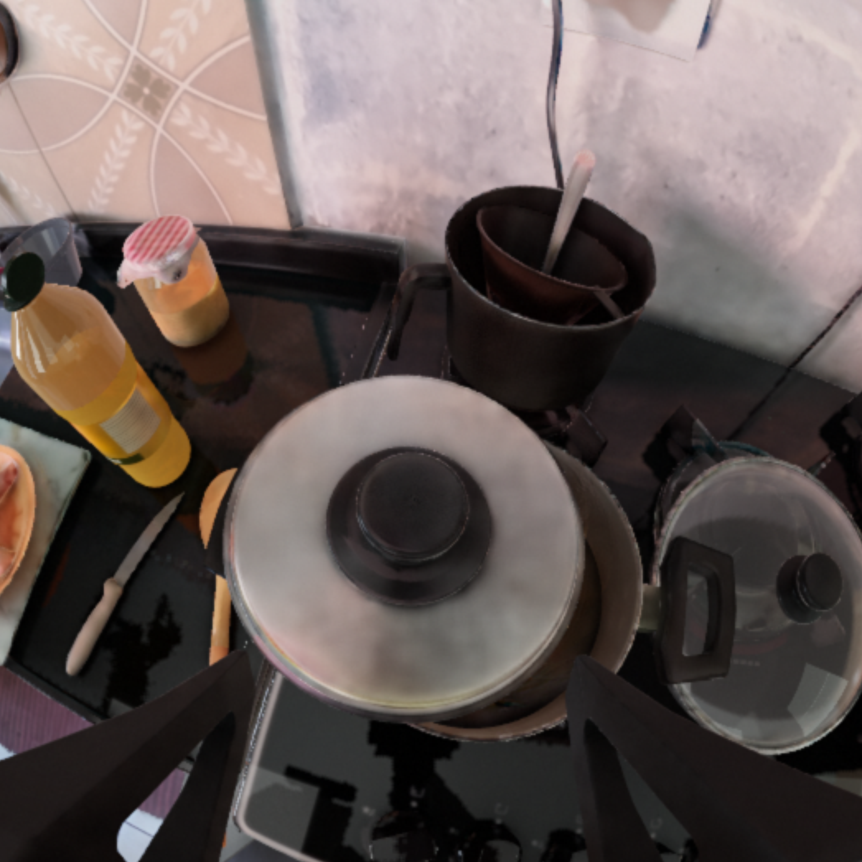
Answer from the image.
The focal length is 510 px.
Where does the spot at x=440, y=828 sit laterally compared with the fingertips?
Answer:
right by 0.019 m
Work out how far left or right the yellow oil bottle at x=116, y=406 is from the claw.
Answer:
left by 0.224 m
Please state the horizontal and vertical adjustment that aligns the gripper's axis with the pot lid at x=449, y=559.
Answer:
right by 0.014 m, then down by 0.026 m
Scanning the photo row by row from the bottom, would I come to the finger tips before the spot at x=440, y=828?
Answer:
no
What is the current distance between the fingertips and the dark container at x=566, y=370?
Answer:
0.268 m
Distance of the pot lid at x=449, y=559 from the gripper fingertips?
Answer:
0.101 m
